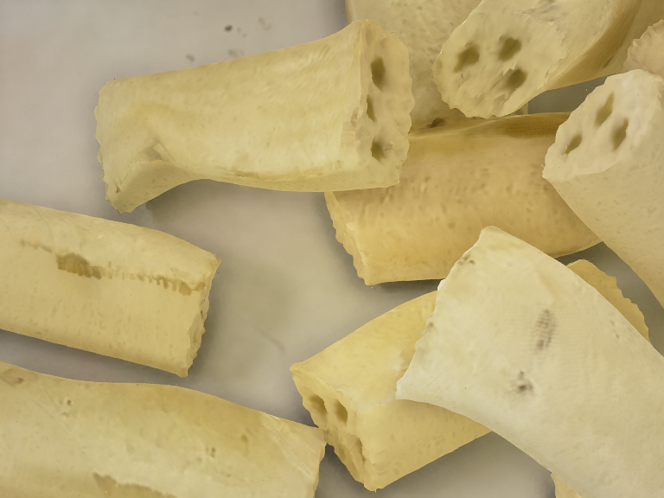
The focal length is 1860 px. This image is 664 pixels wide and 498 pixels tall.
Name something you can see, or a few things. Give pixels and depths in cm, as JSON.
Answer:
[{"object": "loofah sponge", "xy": [321, 126], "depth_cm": 74.1}]

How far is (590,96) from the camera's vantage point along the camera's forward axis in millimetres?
755

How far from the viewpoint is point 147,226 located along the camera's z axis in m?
0.833

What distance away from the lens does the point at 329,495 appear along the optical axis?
786 millimetres

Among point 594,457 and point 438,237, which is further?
point 438,237

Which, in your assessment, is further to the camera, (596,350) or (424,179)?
(424,179)

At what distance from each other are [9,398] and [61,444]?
0.097 ft

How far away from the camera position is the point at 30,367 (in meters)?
0.801

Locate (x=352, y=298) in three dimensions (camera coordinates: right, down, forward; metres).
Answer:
(0.009, 0.022, 0.826)

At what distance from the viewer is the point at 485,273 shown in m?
0.714

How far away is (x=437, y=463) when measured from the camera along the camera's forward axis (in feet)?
2.612

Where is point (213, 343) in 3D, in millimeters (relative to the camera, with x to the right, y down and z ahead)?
(-52, 41, 812)

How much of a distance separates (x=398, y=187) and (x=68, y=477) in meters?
0.185

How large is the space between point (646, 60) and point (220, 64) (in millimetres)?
180

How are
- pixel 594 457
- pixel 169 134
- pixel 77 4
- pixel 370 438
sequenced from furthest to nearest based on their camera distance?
pixel 77 4 → pixel 169 134 → pixel 370 438 → pixel 594 457

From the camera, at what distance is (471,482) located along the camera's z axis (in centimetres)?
79.4

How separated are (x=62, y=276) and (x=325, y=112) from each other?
13.0 cm

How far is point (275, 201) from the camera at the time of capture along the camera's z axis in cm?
84.3
